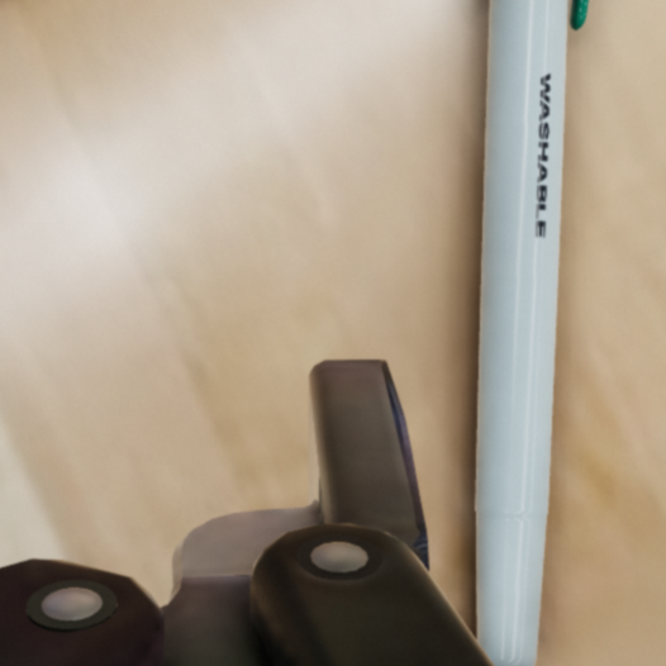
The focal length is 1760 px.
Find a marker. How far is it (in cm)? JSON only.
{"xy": [505, 310], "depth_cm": 23.5}
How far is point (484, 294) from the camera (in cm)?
23.8
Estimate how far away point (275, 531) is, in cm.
13.6
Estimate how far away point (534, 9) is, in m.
0.234
